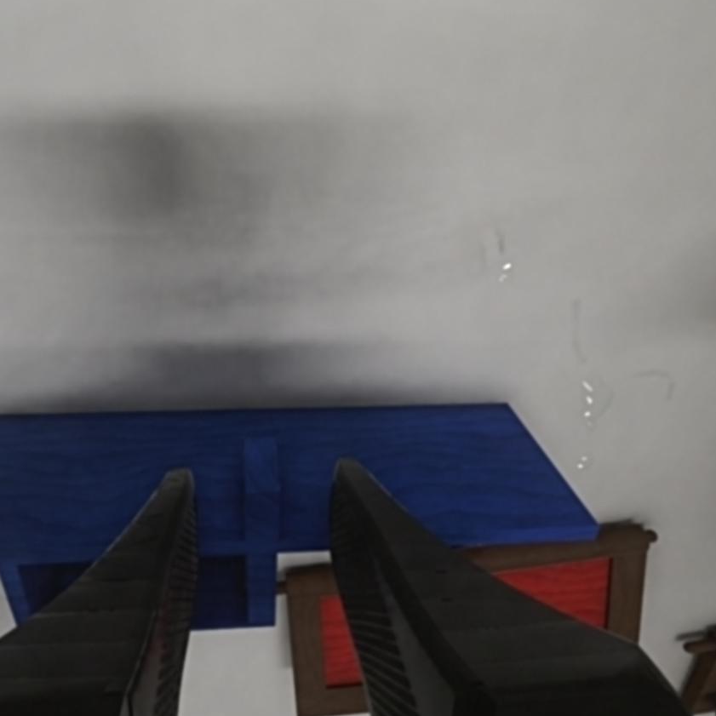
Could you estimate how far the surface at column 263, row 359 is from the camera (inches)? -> 6.6 inches
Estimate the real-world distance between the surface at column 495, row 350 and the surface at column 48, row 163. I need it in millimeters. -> 142 millimeters
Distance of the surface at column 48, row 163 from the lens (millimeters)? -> 126 millimeters
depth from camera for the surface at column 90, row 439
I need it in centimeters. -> 15.2 centimeters
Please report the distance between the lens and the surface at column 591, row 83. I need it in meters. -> 0.145 meters
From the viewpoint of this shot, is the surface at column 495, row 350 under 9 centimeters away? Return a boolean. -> false
